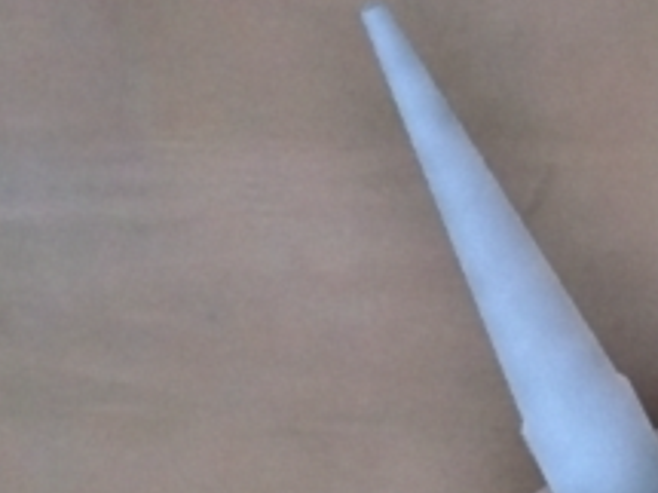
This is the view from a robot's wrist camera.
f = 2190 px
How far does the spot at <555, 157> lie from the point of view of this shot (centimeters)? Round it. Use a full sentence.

The spot at <555, 157> lies at roughly 29 centimeters from the camera.

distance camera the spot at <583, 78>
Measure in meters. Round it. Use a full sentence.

Measured from the camera, the spot at <583, 78> is 0.29 meters away.

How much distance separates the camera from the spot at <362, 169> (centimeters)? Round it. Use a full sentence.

The z-distance from the camera to the spot at <362, 169> is 31 centimeters.

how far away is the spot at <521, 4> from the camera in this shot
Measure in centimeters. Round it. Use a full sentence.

Along the camera's viewing axis, the spot at <521, 4> is 29 centimeters out.

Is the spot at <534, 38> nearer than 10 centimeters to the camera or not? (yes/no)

No.

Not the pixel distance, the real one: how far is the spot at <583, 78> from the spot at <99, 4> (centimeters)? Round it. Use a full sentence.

The distance of the spot at <583, 78> from the spot at <99, 4> is about 7 centimeters.

